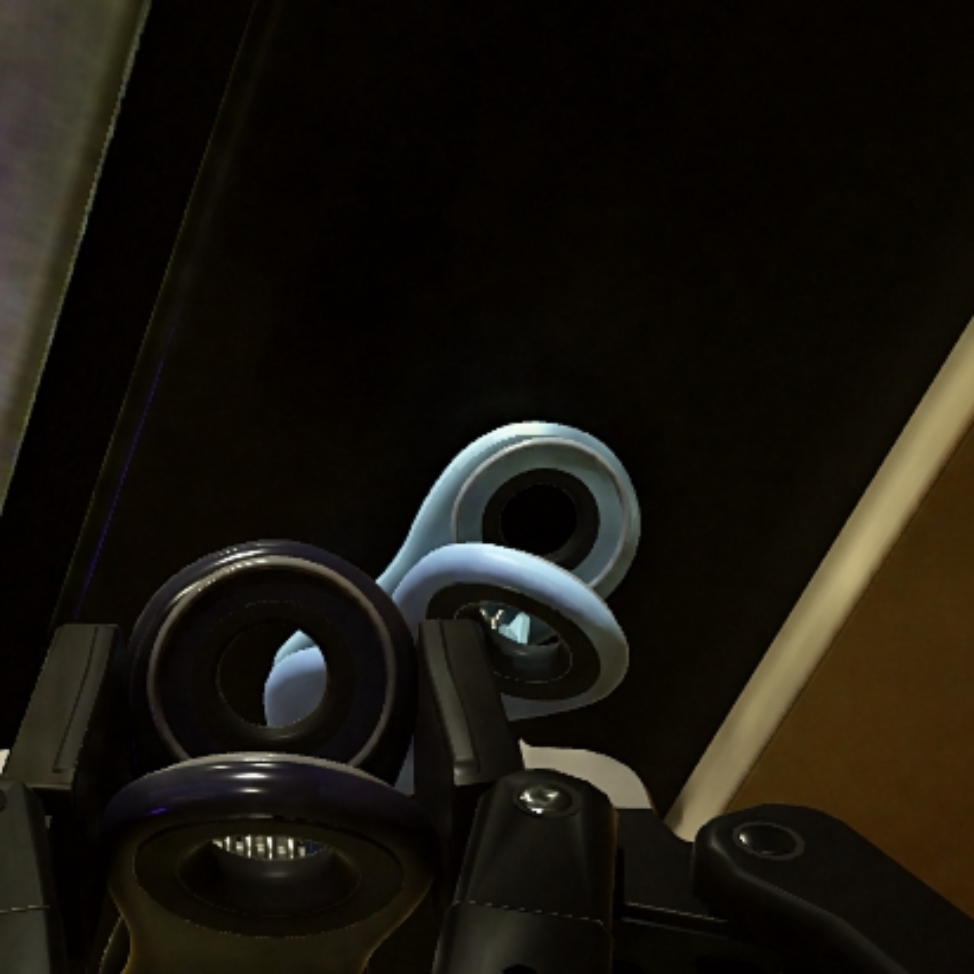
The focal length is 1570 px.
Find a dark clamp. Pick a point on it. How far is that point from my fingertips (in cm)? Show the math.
Where the fingertips would meet: at (270, 692), depth ~ 18.2 cm
Dark clamp: at (216, 885), depth ~ 15.6 cm
Forward = object depth - fingertip depth = 15.6 - 18.2 = -2.6 cm
Right of the fingertips ~ -0.5 cm
Down from the fingertips ~ 1.7 cm
Distance = sqrt(forward**2 + right**2 + down**2) = sqrt((-2.6)**2 + (-0.5)**2 + 1.7**2) = 3.1 cm
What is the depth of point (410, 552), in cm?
24.6
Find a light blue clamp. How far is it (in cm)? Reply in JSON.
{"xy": [459, 570], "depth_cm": 21.6}
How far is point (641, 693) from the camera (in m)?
0.267
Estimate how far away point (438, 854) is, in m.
0.151
